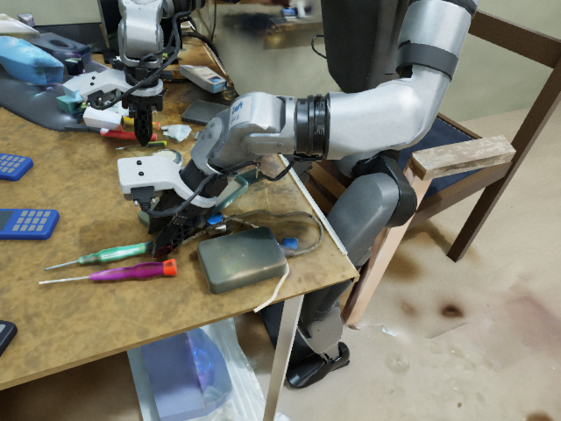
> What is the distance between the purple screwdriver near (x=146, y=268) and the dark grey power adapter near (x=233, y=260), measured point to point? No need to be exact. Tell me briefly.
11cm or so.
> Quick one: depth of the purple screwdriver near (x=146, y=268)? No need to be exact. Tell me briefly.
Maybe 49cm.
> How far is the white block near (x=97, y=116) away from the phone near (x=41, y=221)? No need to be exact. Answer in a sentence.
My estimate is 25cm.
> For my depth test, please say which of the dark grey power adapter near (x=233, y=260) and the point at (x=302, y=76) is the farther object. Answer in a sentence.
That's the point at (x=302, y=76).
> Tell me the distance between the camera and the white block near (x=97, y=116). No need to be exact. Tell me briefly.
Somewhere near 71cm.
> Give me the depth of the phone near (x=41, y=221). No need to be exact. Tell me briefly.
Maybe 54cm.
